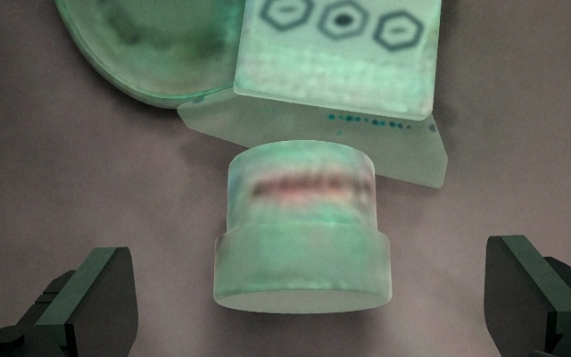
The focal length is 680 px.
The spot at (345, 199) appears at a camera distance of 7.9 inches.
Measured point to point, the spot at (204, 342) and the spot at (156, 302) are 0.9 inches apart.
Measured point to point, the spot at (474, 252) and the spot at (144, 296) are 4.7 inches apart.
